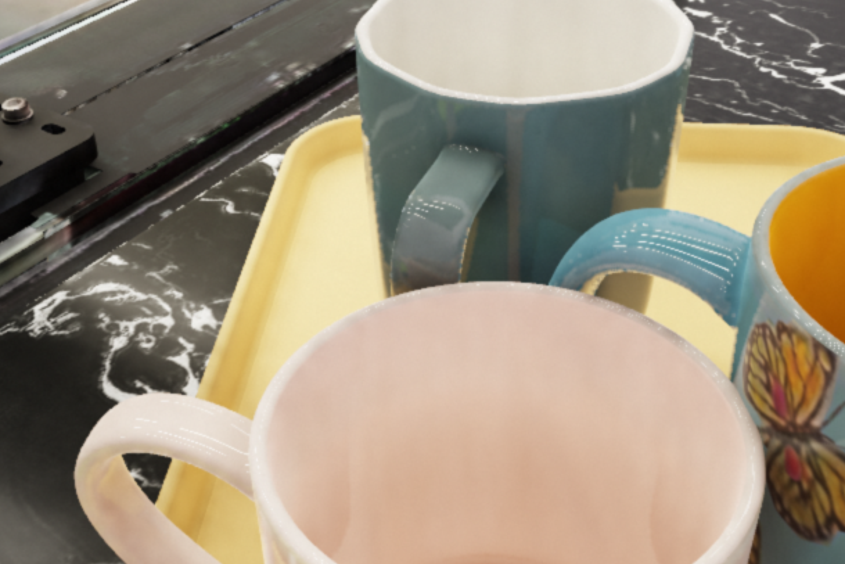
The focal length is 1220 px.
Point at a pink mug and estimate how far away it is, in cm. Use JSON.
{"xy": [581, 491], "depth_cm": 26.8}
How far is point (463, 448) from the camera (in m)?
0.269
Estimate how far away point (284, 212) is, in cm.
42.8
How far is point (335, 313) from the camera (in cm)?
39.0
